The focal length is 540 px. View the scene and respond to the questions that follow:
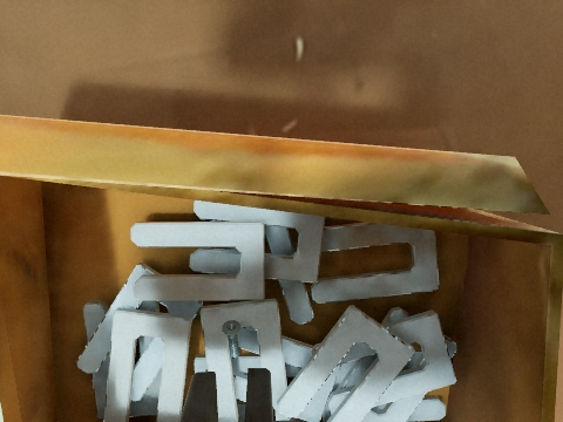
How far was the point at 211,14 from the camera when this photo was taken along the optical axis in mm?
207

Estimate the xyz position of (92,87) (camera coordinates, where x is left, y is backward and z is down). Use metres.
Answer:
(0.075, -0.209, -0.049)

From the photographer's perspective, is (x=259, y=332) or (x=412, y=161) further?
(x=259, y=332)

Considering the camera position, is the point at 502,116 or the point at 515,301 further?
the point at 502,116

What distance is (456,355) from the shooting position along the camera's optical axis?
0.220 meters

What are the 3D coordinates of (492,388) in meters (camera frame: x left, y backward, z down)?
(-0.068, -0.178, 0.058)

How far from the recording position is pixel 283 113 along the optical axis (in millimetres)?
214

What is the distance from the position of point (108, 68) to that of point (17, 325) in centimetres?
10.3

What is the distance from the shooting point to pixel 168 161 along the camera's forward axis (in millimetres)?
131

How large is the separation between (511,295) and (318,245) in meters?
0.070

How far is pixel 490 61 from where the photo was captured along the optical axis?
21.4 cm

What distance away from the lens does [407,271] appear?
214 millimetres

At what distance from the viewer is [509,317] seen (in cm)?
16.3

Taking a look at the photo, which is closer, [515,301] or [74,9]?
[515,301]

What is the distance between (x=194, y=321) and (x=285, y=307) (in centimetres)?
3.8

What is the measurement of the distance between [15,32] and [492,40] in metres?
0.186

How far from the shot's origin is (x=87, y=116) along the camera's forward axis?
8.31 inches
